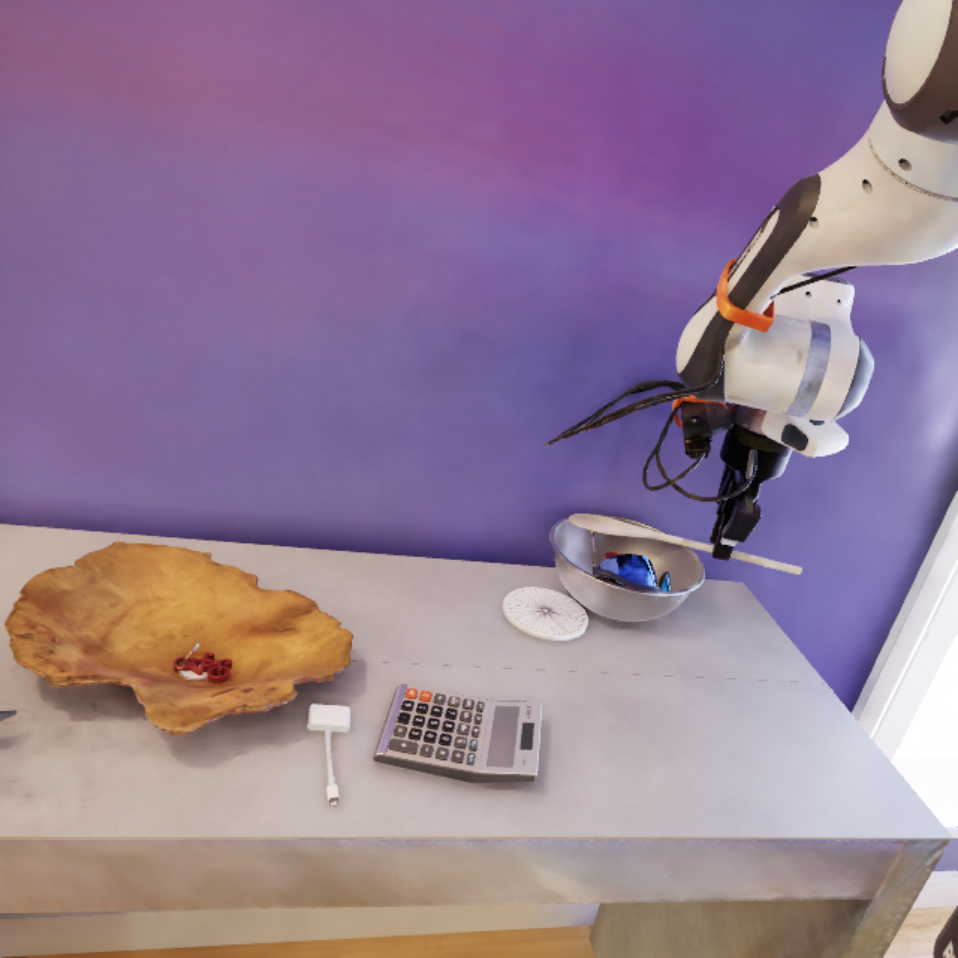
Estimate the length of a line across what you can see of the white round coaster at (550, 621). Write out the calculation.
Physical size ≈ 10.4 cm
Edges: (504, 600), (586, 627)
Size in the image = √((586 − 504)² + (627 − 600)²) = 86 px
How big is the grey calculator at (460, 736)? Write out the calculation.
Physical size ≈ 14.3 cm
Edges: (383, 726), (538, 747)
Size in the image = √((538 − 383)² + (747 − 726)²) = 156 px
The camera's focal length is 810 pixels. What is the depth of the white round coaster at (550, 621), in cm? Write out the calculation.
Depth = focal length × physical size / size in the image = 810 × 10.4 / 86 = 98.0 cm
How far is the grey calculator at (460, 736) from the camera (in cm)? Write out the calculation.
Depth = focal length × physical size / size in the image = 810 × 14.3 / 156 = 74.2 cm
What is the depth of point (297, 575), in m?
0.963
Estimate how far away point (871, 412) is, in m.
1.107
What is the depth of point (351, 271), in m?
0.897
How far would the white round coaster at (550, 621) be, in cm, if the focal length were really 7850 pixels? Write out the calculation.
Depth = focal length × physical size / size in the image = 7850 × 10.4 / 86 = 949.3 cm
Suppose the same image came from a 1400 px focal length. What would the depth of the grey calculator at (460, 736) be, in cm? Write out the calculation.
Depth = focal length × physical size / size in the image = 1400 × 14.3 / 156 = 128.3 cm
